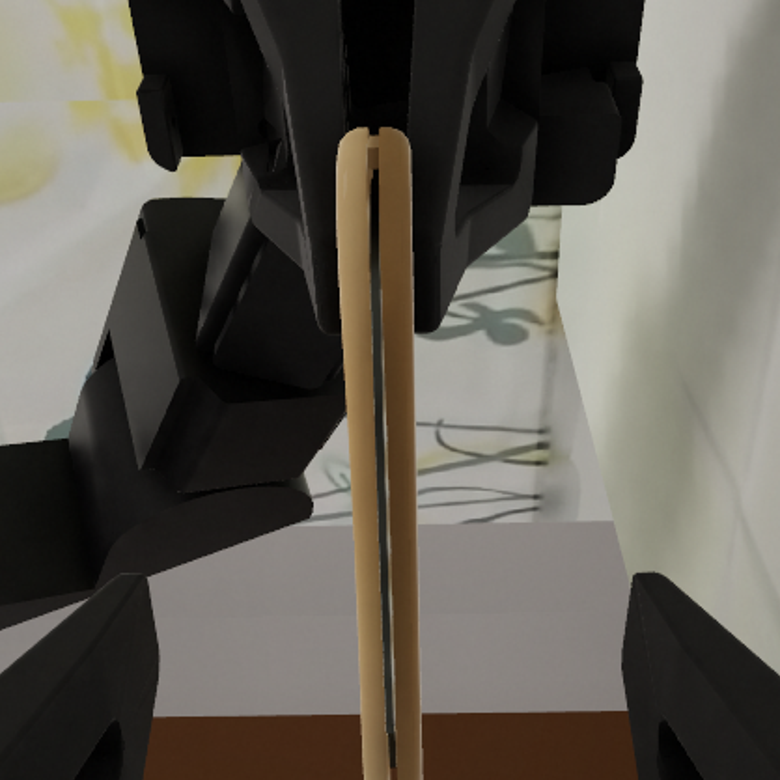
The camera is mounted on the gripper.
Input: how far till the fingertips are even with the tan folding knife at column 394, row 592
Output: 0.7 inches.
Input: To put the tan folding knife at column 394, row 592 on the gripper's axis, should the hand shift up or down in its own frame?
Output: Down.
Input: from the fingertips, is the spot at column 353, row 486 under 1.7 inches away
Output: Yep.
